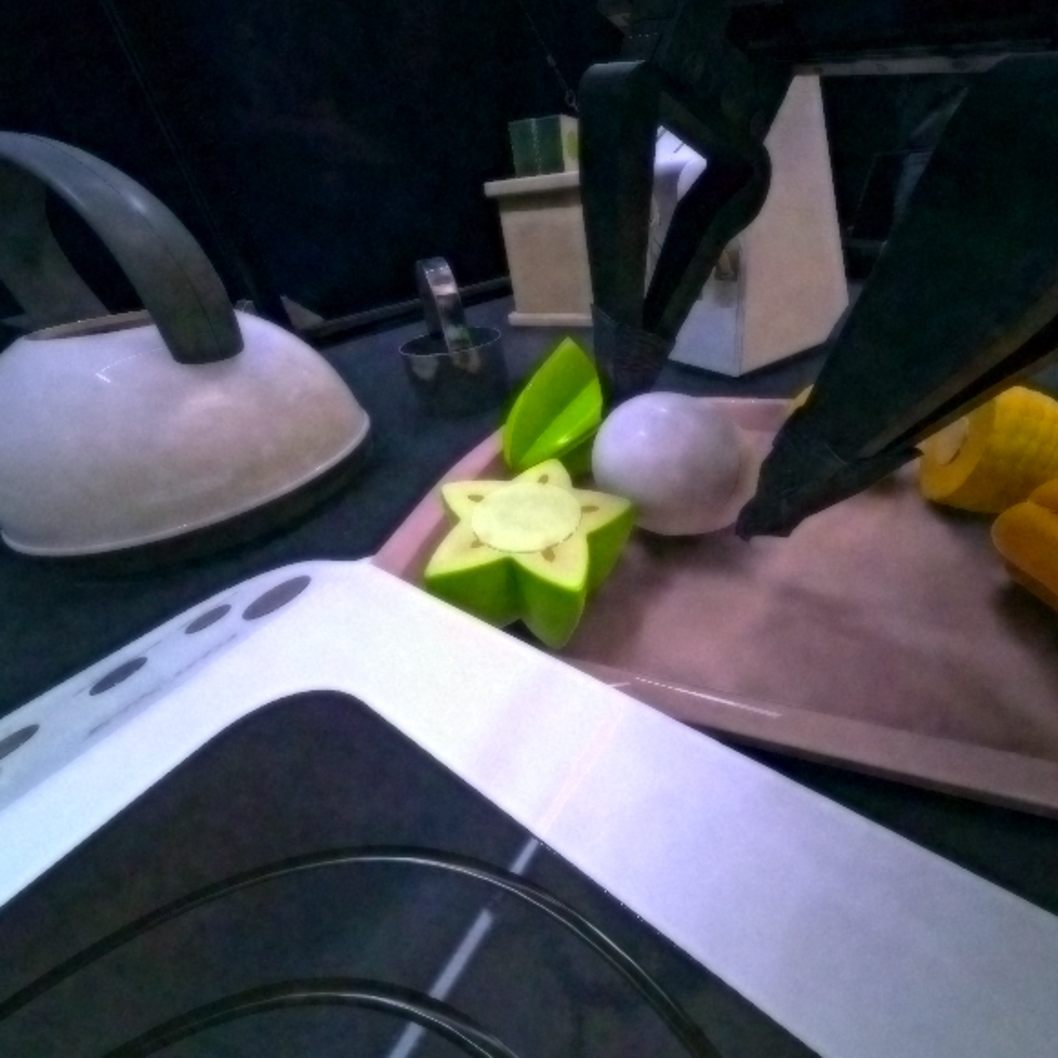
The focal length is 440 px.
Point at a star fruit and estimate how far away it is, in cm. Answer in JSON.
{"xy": [501, 549], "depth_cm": 9.2}
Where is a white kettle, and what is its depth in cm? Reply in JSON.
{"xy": [128, 481], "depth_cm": 13.2}
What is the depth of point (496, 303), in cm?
52.0
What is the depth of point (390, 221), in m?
0.44
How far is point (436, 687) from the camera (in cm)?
6.5
